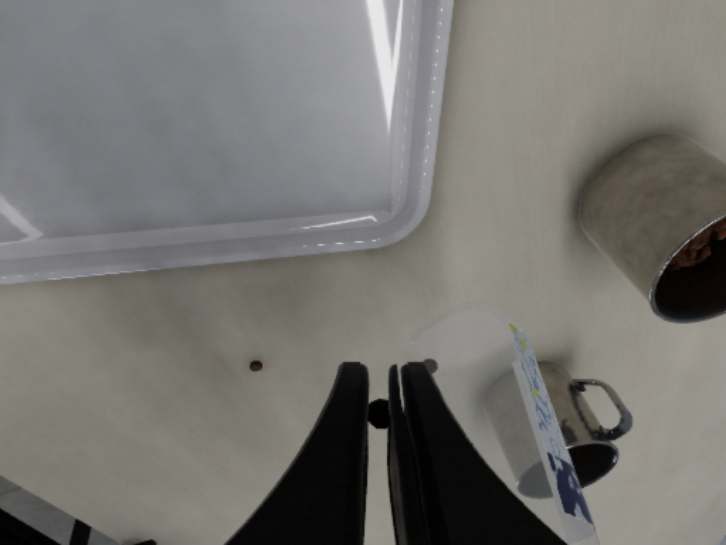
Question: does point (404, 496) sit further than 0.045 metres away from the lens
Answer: Yes

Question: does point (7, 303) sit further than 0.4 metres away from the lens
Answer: No

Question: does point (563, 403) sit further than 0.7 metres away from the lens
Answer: No

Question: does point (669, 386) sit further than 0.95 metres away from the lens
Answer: No

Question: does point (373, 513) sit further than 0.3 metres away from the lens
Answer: Yes

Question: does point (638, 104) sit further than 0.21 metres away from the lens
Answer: Yes

